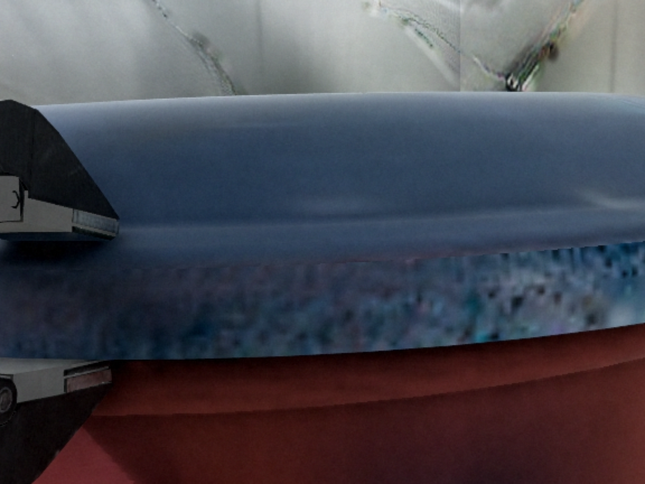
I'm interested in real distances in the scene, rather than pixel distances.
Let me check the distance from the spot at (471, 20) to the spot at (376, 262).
approx 69.2 cm
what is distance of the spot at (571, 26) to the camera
62.9 cm.
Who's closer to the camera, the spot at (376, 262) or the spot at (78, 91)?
The spot at (376, 262) sits closer.
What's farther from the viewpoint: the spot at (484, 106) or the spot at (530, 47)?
My answer is the spot at (530, 47).
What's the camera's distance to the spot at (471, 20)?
Depth: 76.8 cm.
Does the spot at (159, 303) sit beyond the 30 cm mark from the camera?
no
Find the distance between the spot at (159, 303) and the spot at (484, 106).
About 12.3 cm apart.
